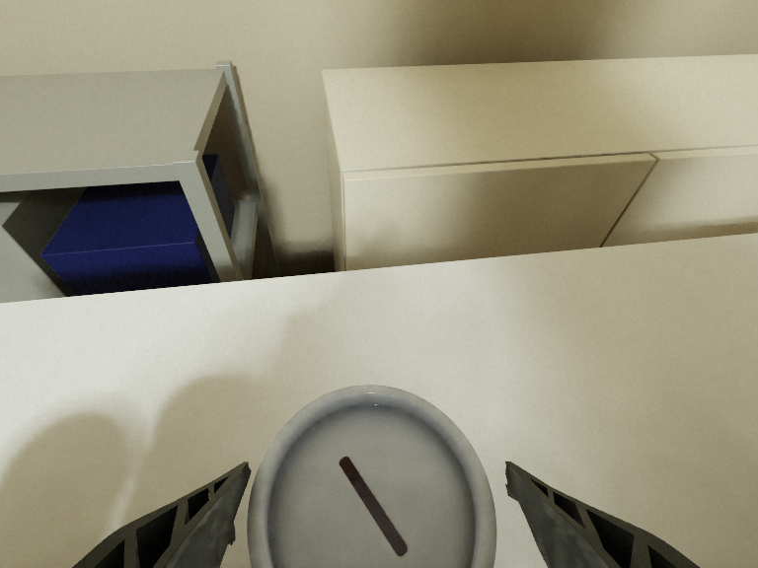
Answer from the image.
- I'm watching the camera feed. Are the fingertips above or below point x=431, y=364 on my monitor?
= Below.
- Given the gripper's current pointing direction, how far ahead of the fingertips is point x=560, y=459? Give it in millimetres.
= 93
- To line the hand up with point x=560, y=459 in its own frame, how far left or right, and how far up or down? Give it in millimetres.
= right 115; down 53
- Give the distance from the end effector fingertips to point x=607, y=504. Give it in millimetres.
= 167
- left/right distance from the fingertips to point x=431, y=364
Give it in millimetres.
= right 46
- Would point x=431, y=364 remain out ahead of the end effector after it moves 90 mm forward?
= Yes.
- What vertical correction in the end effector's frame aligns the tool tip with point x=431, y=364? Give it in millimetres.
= down 11
